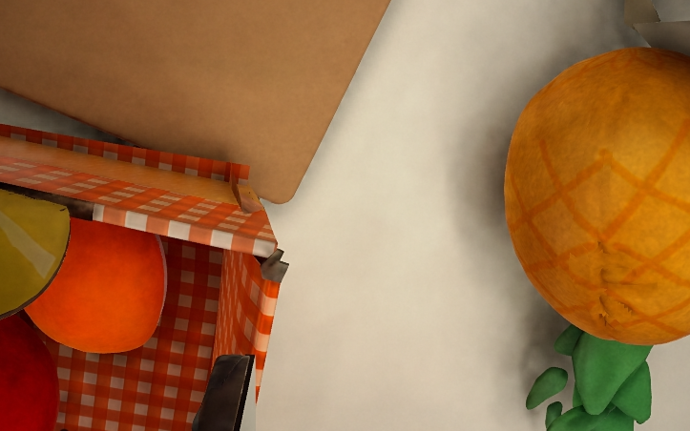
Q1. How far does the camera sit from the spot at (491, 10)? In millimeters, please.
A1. approximately 306 millimeters

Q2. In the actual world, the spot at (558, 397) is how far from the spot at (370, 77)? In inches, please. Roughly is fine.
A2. approximately 7 inches

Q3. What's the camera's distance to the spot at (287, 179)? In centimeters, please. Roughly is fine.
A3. approximately 31 centimeters

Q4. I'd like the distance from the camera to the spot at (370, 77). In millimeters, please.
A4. approximately 312 millimeters

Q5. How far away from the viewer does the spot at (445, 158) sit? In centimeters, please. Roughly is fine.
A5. approximately 33 centimeters

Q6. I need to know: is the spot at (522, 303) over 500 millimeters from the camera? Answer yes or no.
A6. no

